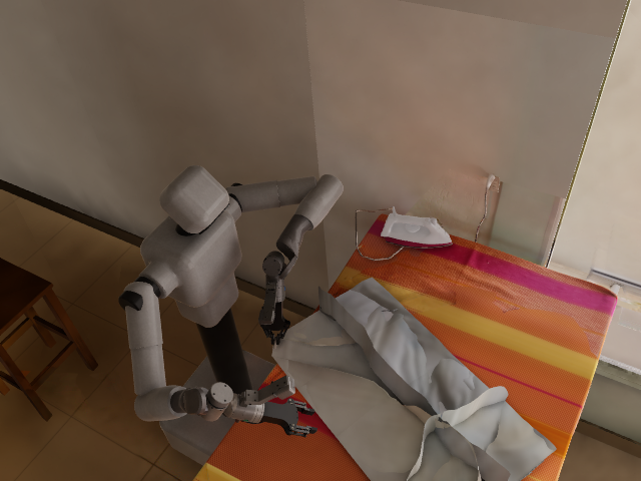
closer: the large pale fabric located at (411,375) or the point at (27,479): the large pale fabric located at (411,375)
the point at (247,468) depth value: 1.62 m
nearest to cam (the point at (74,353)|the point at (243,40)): the point at (243,40)
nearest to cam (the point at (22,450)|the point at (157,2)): the point at (157,2)
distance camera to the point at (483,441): 1.60 m
